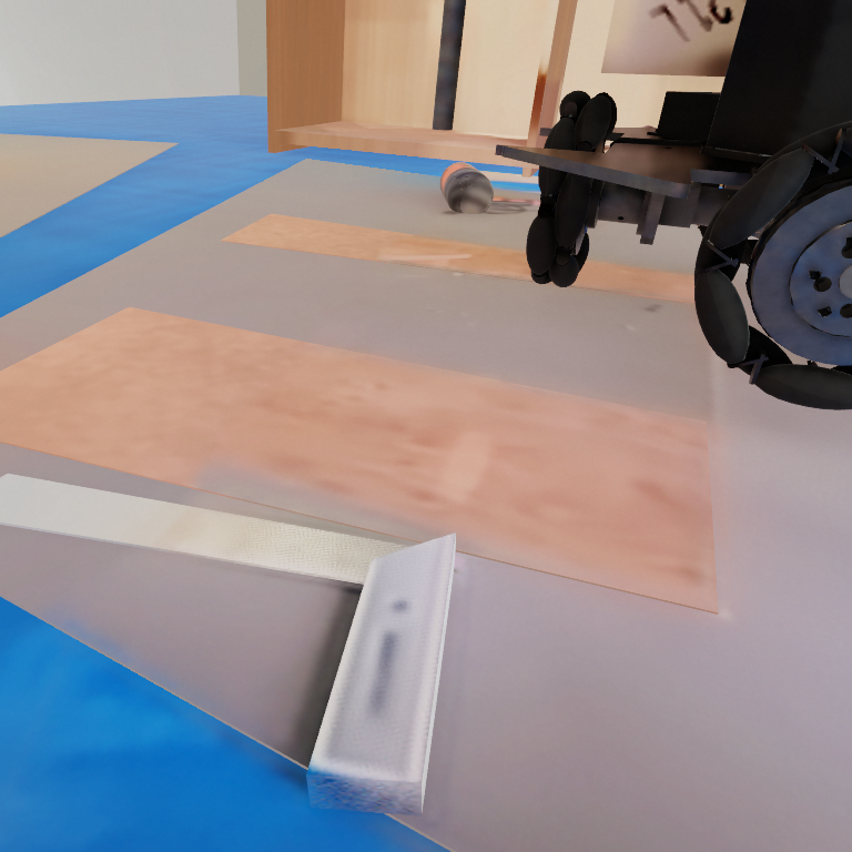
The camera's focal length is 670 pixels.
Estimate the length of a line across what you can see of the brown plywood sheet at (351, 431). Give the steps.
Actual size ≈ 48.1 cm
Opposite edges: (31, 355), (712, 518)
Apparent size = √((712 − 31)² + (518 − 355)²) = 700 px
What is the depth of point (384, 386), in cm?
50.0
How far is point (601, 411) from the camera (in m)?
0.475
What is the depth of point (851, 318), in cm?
40.6
